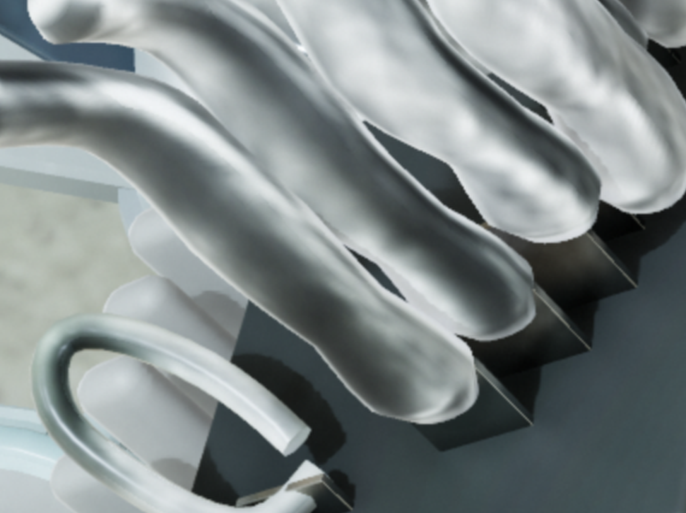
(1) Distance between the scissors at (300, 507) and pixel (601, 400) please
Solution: 5.9cm
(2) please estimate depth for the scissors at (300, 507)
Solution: 57.7cm
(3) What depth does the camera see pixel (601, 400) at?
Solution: 55.5cm
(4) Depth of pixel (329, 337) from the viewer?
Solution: 54.3cm
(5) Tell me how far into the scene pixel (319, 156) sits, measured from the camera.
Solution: 52.9cm
